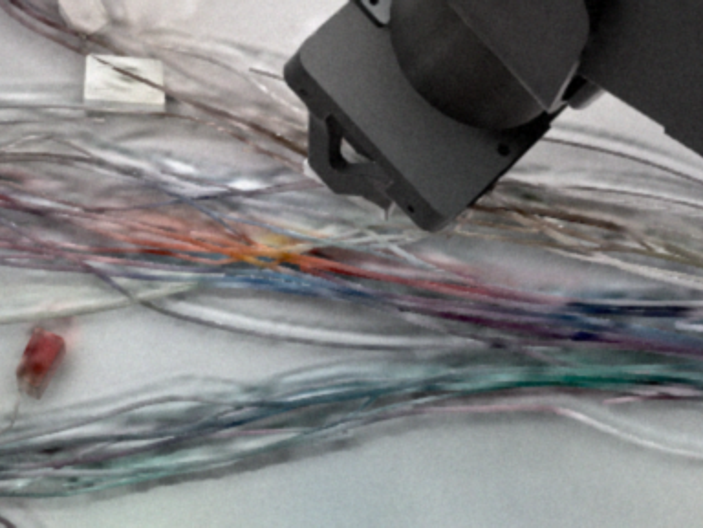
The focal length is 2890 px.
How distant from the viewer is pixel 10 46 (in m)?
0.996

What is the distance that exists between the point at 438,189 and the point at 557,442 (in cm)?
11.5

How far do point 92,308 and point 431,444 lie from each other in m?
0.118

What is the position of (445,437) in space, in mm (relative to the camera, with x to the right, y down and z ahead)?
(29, 54, 898)

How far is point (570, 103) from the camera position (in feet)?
2.653

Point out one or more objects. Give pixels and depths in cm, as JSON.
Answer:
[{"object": "loose white connector", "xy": [99, 88], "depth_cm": 97.3}]

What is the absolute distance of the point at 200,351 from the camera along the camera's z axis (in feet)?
3.008

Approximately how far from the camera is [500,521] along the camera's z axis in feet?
2.882

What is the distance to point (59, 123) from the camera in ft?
3.199

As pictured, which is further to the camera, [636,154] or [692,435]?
[636,154]

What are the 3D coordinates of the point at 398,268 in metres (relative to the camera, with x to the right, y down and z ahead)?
(0.015, 0.001, 0.939)

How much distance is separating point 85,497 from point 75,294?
79mm

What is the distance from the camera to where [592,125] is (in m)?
0.978

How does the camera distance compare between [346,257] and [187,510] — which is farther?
[346,257]

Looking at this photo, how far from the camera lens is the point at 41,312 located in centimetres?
92.2

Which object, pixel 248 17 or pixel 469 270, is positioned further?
pixel 248 17

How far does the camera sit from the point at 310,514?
34.61 inches

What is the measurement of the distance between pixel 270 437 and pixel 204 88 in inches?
5.76
